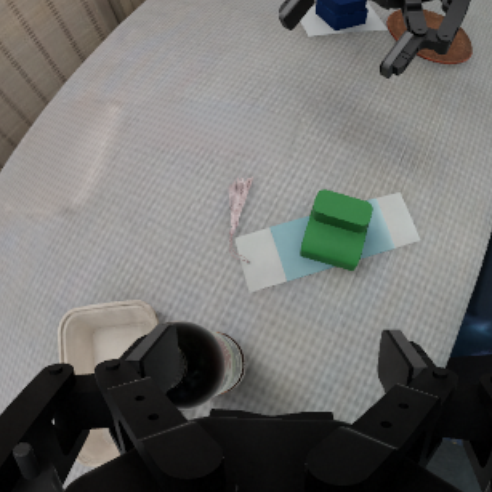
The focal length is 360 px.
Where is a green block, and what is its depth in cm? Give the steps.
Pixel: (342, 231)
Edges: (327, 264), (346, 195)
Size in the image = √((346 − 327)² + (264 − 195)²) = 72 px
Actual size ≈ 7.9 cm
Distance from the camera = focal length × actual size / size in the image = 360 × 7.9 / 72 = 39.5 cm
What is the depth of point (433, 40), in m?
0.204
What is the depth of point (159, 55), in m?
0.472
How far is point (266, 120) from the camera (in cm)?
44.3
